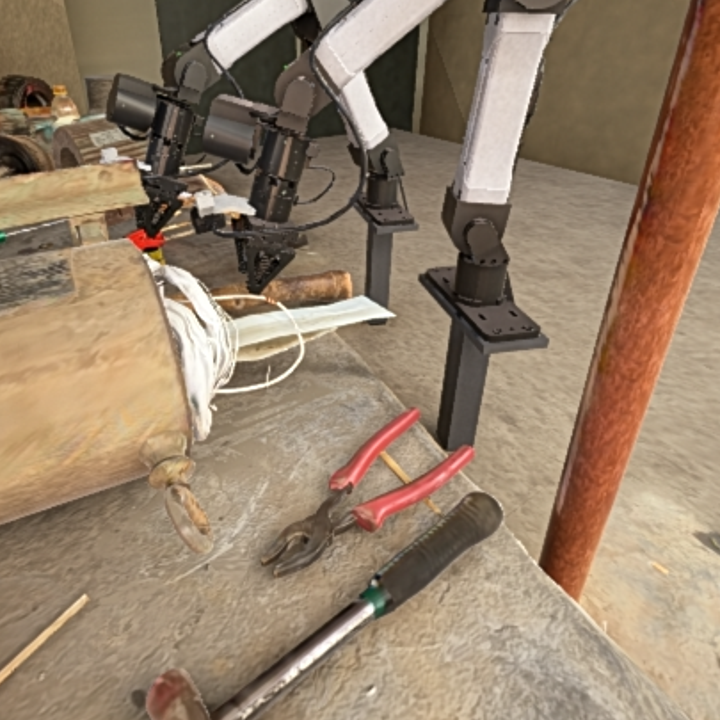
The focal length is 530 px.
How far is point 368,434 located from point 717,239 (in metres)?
1.60

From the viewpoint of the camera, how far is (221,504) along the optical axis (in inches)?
17.57

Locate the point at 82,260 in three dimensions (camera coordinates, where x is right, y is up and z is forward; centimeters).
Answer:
(-21.2, 7.7, 36.2)

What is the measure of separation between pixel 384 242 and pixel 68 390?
866mm

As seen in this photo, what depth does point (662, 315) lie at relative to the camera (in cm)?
44.8

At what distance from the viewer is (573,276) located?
1.49 m

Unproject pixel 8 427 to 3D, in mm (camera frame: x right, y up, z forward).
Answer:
(-230, -44, 308)

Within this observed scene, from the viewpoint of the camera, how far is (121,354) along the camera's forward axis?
342 mm

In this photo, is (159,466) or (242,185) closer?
(159,466)

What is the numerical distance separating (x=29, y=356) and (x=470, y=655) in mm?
342

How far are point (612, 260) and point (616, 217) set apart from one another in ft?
1.27

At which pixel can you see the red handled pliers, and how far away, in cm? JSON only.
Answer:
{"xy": [416, 489], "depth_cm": 45.8}

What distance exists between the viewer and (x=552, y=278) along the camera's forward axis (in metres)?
1.48

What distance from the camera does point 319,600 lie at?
38.8cm

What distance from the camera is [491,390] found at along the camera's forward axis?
1.03 metres

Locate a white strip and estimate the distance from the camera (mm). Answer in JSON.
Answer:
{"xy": [342, 310], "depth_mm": 525}

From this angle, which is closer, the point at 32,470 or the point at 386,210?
the point at 32,470

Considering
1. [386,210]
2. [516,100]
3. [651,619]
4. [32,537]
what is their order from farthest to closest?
[386,210], [651,619], [516,100], [32,537]

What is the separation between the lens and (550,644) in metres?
0.38
